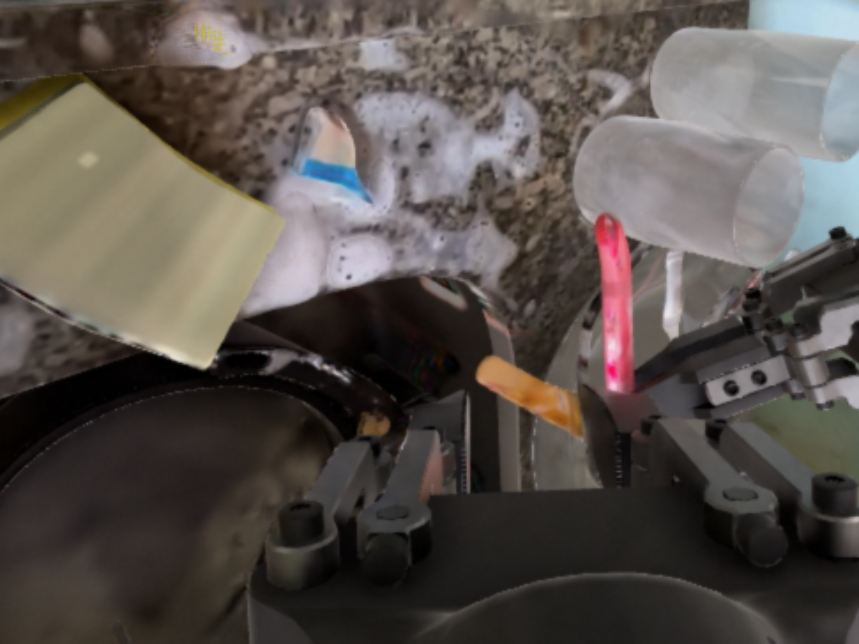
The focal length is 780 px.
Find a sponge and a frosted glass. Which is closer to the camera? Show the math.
Sponge: at (145, 268), depth ≈ 29.3 cm
Frosted glass: at (752, 207), depth ≈ 44.7 cm
Comparison: 29.3 < 44.7
Closer: sponge
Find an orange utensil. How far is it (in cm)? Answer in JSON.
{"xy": [554, 409], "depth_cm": 45.1}
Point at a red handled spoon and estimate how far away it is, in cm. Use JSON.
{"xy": [614, 282], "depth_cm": 27.8}
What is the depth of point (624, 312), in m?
0.279
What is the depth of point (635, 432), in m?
0.165
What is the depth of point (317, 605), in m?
0.103
